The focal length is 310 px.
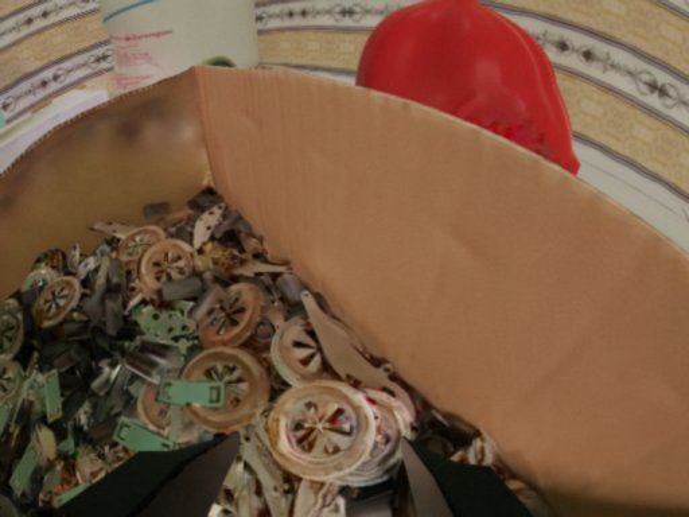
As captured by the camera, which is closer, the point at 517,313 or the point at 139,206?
the point at 517,313

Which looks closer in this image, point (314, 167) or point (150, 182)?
point (314, 167)

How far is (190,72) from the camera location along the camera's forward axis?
0.520ft

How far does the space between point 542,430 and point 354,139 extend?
0.320 ft

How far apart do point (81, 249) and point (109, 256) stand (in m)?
0.049

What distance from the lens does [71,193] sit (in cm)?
14.9

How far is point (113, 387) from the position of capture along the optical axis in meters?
0.111

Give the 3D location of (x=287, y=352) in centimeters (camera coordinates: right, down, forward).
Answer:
(-2.2, 3.6, 11.5)

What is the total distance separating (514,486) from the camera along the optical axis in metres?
0.074

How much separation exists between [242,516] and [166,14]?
701 millimetres

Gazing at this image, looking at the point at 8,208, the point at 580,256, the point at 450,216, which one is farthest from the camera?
the point at 8,208

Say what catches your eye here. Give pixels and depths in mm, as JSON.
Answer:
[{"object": "small green clip", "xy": [125, 432], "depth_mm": 90}, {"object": "slotted disc", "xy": [364, 419], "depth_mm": 96}]

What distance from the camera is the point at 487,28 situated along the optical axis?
0.213 metres

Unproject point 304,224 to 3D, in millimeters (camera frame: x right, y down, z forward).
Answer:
(-16, -14, 128)

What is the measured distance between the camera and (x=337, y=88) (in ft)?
0.256

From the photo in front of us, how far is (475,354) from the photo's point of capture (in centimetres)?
7.9

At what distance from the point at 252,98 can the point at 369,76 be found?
207 millimetres

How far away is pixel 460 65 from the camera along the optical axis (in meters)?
0.224
